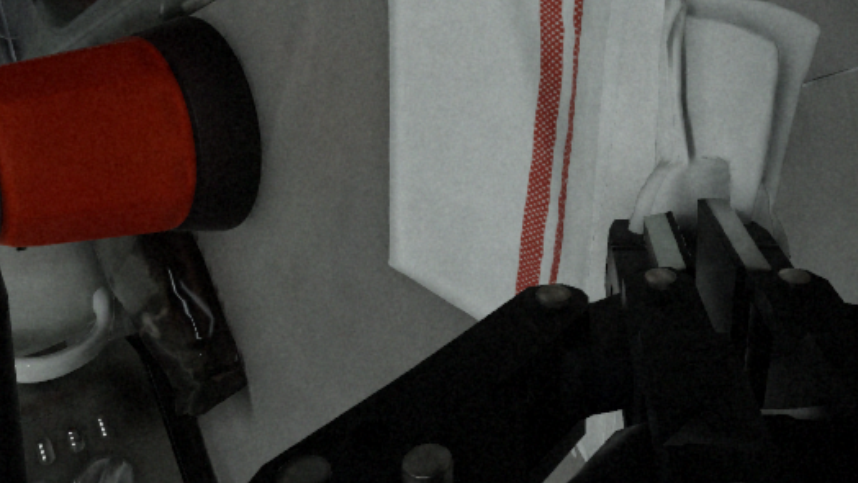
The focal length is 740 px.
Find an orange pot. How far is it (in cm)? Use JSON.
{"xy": [69, 141], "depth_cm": 32.0}
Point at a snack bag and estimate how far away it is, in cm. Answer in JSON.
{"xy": [166, 269], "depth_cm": 42.7}
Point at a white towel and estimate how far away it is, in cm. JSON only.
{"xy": [514, 131], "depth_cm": 25.1}
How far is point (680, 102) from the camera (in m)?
0.160
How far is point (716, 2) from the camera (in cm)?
16.8
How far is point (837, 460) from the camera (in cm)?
8.6
